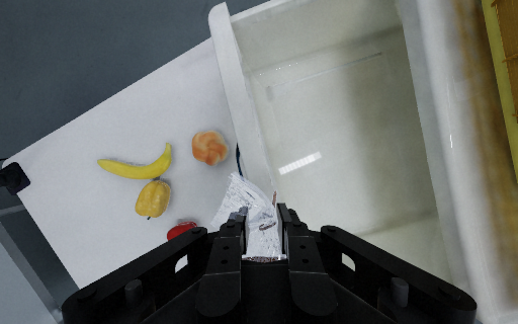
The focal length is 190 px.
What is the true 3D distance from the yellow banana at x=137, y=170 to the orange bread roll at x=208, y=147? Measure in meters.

Around 0.195 m.

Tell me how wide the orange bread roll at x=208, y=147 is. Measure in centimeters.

Something like 9.2 cm.

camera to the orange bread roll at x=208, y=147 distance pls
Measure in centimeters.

Looks like 47.6 cm.

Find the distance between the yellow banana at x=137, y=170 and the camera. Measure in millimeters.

Somewhere near 481 mm.

